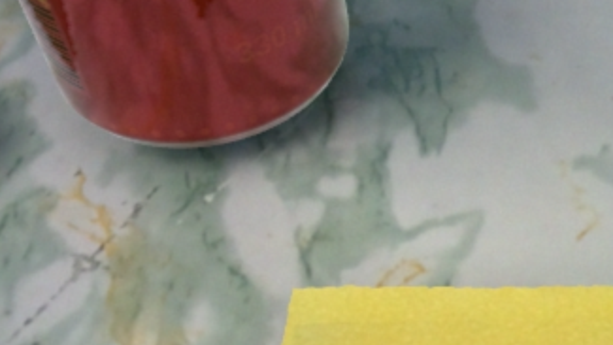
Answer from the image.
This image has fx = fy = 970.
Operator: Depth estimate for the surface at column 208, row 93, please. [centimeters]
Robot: About 19.8 cm.
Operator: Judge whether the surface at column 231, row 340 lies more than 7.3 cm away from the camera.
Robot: Yep.
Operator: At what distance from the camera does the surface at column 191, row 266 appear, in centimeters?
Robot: About 19.6 cm.
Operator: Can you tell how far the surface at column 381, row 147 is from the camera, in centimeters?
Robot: About 21.2 cm.
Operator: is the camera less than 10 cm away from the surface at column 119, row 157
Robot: Nope.
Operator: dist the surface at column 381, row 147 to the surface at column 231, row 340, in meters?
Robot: About 0.056 m.
